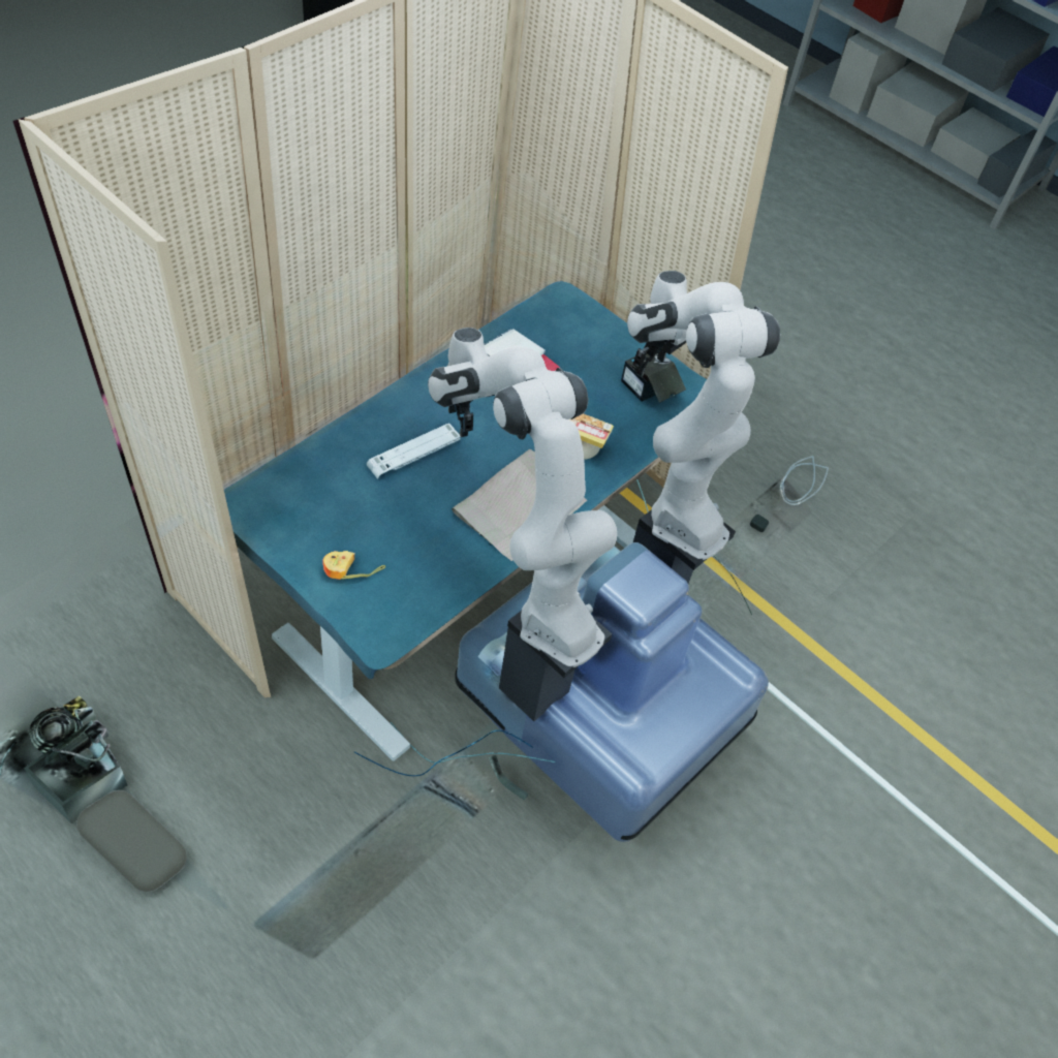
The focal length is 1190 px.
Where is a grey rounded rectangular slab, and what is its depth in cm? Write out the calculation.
Pixel: (110, 820)
Edges: (93, 802), (170, 878)
Apparent span = sqrt((170 - 93)^2 + (878 - 802)^2) = 108 px
Actual span: about 31.5 cm
Depth = focal length * actual span / apparent span = 1190 * 31.5 / 108 = 347.1 cm
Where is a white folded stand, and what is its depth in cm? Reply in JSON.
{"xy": [399, 458], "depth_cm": 329.0}
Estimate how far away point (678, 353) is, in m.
3.79
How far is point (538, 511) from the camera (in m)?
2.67
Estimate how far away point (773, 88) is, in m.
2.93
